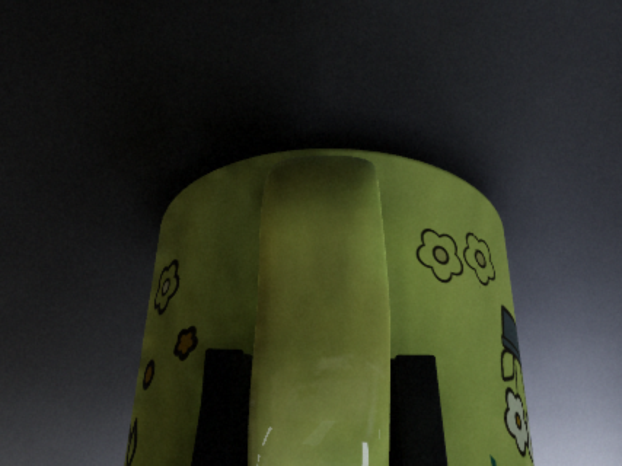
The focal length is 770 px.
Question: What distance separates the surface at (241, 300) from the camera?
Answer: Roughly 14.0 cm from the viewpoint.

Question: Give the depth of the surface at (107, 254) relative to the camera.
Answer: 20.1 cm.

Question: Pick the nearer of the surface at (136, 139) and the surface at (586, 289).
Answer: The surface at (136, 139), by the look of it.

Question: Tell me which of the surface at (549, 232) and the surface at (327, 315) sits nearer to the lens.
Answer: The surface at (327, 315).

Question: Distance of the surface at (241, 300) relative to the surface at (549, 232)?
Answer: It comes to 9.2 cm.

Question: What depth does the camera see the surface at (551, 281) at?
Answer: The camera is 21.4 cm from the surface at (551, 281).

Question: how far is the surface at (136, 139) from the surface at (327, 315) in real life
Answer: About 8.5 cm, straight-line.

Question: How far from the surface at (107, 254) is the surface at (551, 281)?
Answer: That's roughly 12.2 cm.

